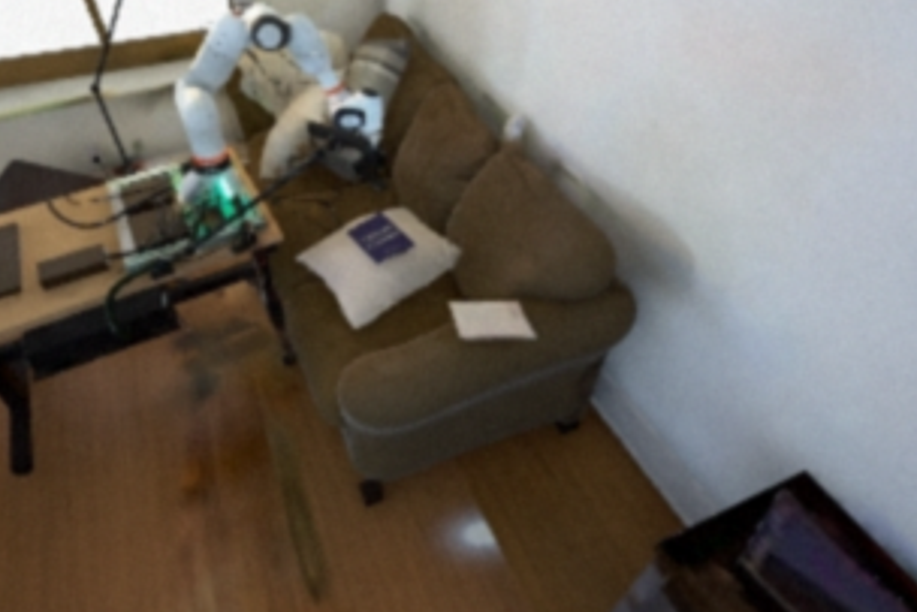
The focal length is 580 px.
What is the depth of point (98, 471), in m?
2.137
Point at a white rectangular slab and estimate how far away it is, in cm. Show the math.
Pixel: (469, 327)
Edges: (456, 319), (527, 319)
Apparent span = 527 − 456 = 71 px
True span ≈ 19.4 cm
Distance = focal length × true span ÷ apparent span = 580 × 19.4 ÷ 71 = 158.5 cm
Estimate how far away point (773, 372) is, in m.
1.425
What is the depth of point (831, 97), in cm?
110.6
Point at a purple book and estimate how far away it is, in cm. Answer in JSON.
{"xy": [375, 242], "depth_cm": 200.5}
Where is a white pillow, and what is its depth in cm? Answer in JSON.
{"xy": [432, 254], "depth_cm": 198.4}
